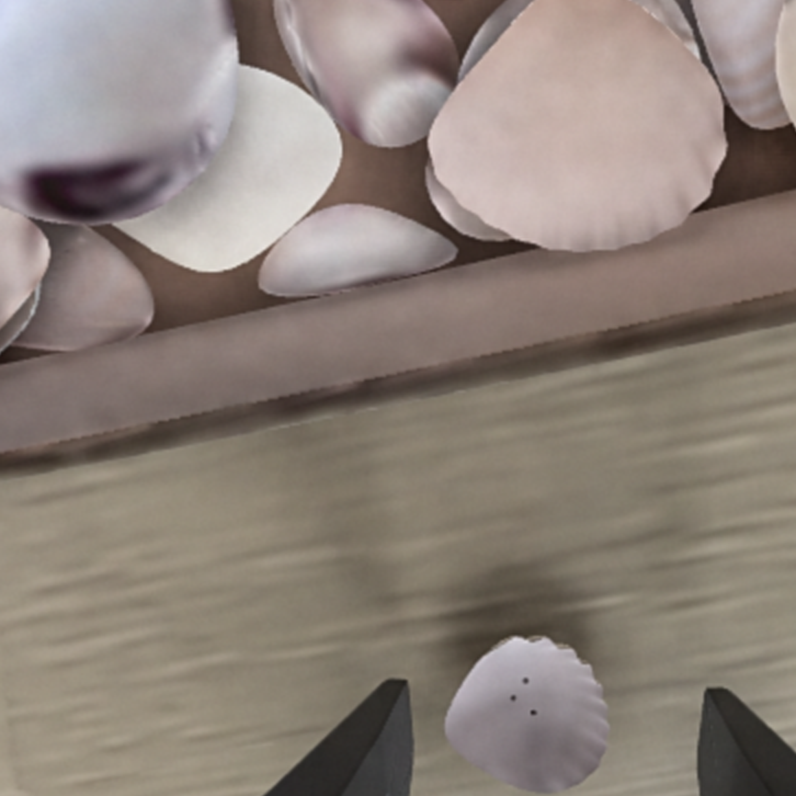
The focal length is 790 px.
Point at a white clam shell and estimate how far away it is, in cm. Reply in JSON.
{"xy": [51, 53], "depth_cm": 7.3}
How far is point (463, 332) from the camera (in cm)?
6.2
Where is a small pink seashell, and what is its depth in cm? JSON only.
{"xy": [547, 713], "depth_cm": 11.9}
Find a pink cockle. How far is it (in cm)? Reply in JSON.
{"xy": [549, 137], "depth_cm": 7.5}
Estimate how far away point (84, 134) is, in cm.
7.6
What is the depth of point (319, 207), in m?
0.088
